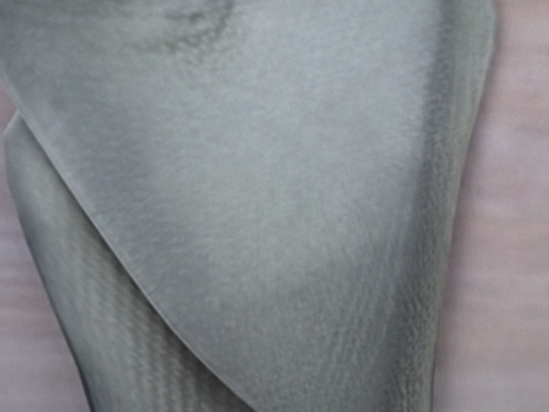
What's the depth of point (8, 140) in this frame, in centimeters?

10.9 cm

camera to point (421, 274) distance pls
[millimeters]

125 mm

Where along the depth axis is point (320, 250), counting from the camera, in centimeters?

11.3 cm

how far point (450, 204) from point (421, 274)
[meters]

0.013 m

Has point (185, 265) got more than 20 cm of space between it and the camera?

no

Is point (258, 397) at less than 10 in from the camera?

yes

